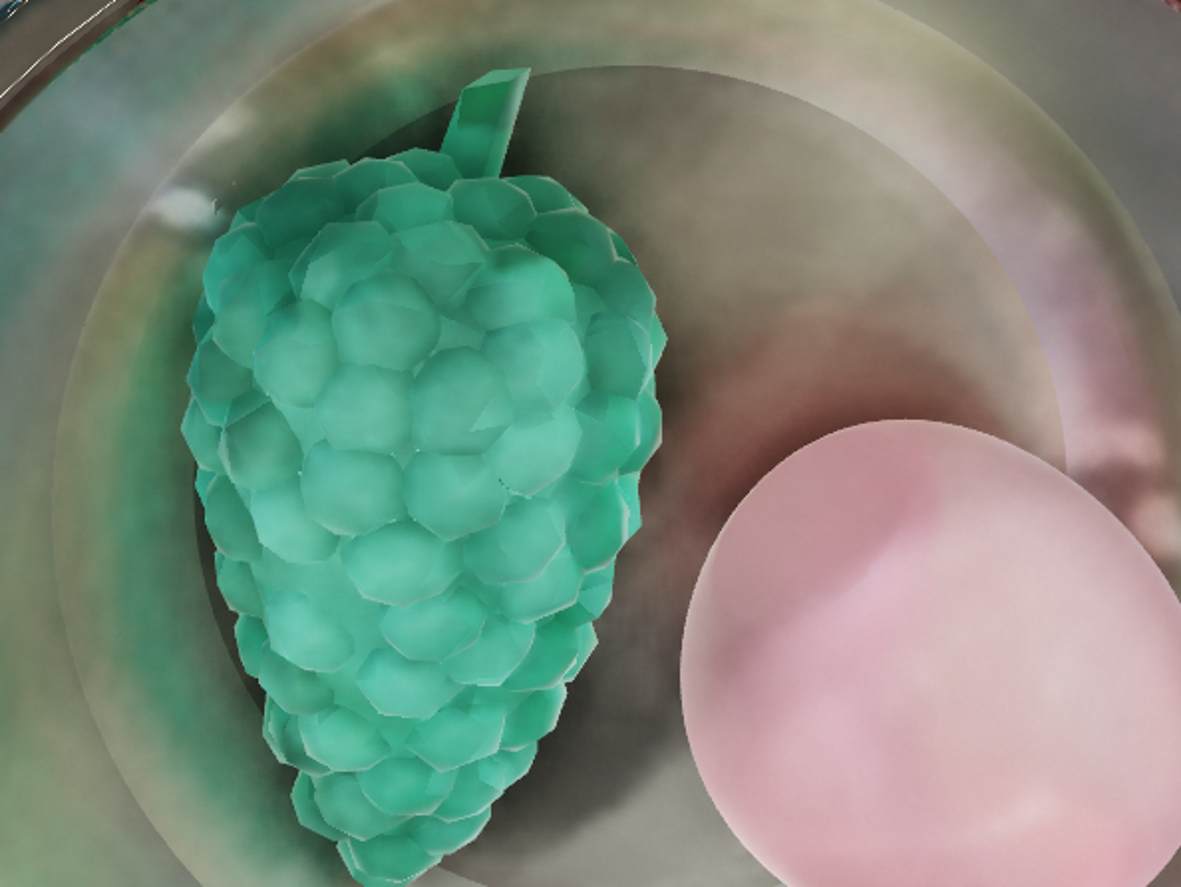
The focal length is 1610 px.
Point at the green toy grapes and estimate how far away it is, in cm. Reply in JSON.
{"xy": [350, 464], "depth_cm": 12.7}
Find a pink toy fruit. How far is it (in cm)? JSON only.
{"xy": [853, 617], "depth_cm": 13.0}
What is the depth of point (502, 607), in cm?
13.7
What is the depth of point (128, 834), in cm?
15.6
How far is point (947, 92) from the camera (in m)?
0.16
